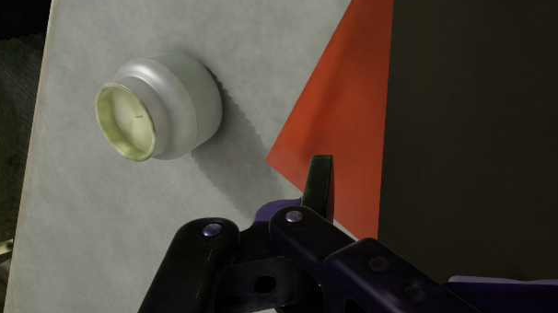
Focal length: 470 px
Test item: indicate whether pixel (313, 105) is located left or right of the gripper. left
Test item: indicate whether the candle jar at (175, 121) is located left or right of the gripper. left
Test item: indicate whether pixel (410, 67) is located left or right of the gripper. left
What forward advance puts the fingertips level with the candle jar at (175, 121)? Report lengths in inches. 6 in
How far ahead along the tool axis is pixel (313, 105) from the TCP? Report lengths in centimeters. 10 cm
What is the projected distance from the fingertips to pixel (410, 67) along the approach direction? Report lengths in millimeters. 30 mm
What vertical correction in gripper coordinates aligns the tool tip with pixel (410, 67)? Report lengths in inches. 1 in up
